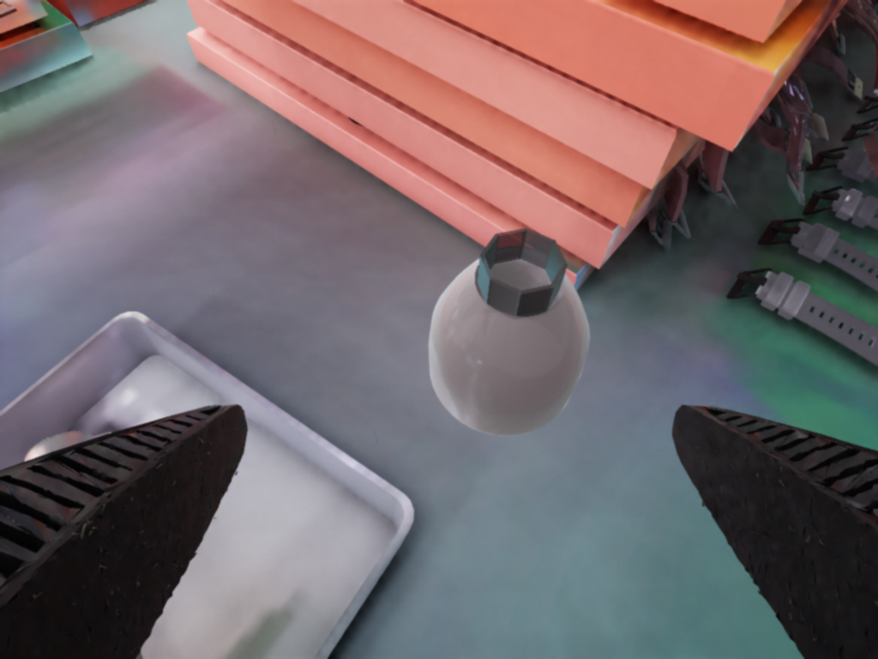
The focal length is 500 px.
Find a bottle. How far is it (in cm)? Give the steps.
Pixel: (522, 383)
Edges: (439, 297), (582, 368)
Size in the image = sqrt((582 - 439)^2 + (368 - 297)^2) = 160 px
Real size ≈ 6.2 cm
Depth = focal length * real size / size in the image = 500 * 6.2 / 160 = 19.4 cm
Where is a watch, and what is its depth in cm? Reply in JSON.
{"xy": [803, 238], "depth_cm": 26.9}
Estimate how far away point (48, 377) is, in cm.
20.4
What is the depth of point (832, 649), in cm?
6.8
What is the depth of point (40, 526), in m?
0.063
